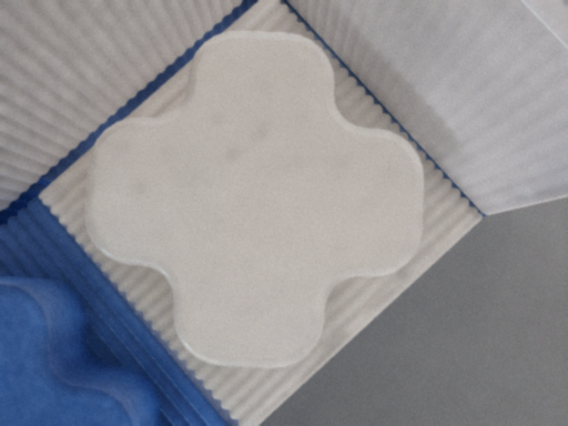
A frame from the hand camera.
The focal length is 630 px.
Point (22, 379) — depth (centimeters)? Answer in a sentence. It's roughly 24.3 cm from the lens.
Give me the range from the camera to point (240, 409). I need it in centimeters. Answer in a sentence. Point (240, 409) sits about 29.1 cm away.
Which is further into the scene, point (276, 113) or point (74, 191)? Tell me briefly. point (74, 191)
What distance separates point (221, 24) from the camera (centimeters)? Tell me briefly. Depth: 31.2 cm.
